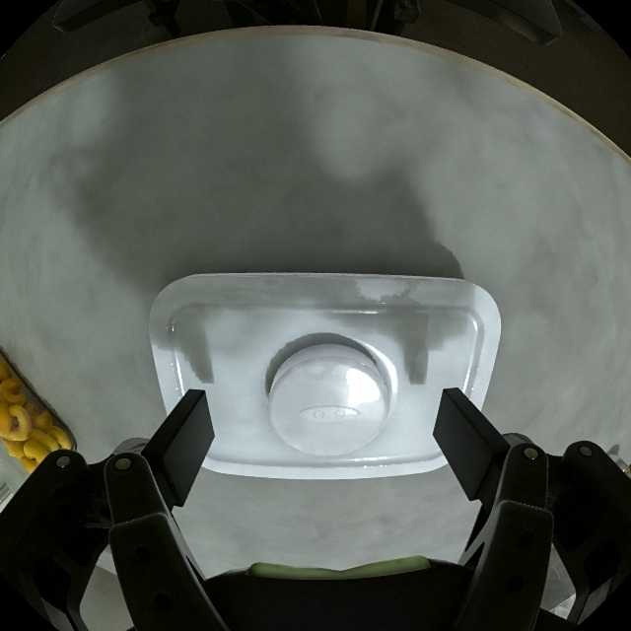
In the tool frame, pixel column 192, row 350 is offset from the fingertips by 2.3 inches to the left, 0.6 inches up and 0.4 inches forward.
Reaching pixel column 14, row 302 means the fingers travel 10.1 inches to the left, 1.4 inches up and 1.6 inches forward.
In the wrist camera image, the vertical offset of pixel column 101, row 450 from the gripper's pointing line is 3.8 inches down.
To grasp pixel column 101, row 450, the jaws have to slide left.
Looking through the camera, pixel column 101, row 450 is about 6.8 inches away.
